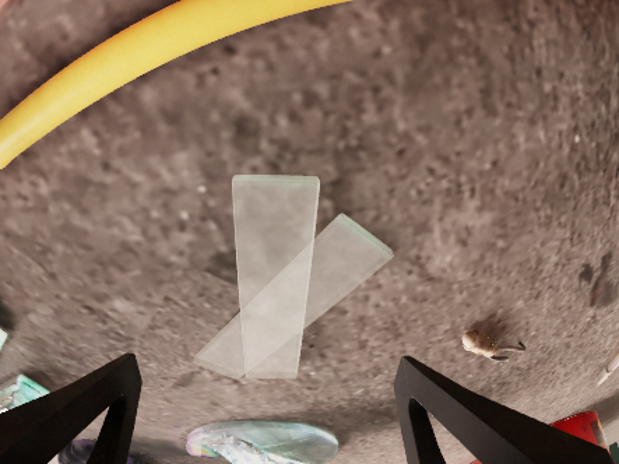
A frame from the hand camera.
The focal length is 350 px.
Horizontally, the spot at pixel (302, 30) is offset from the gripper to the right.
Horizontally, the spot at pixel (375, 32) is offset from the gripper to the right.
The glass strip at (267, 305) sits 4 cm from the gripper's fingertips.
To be level with the spot at pixel (375, 32), the gripper must still advance 2 cm.
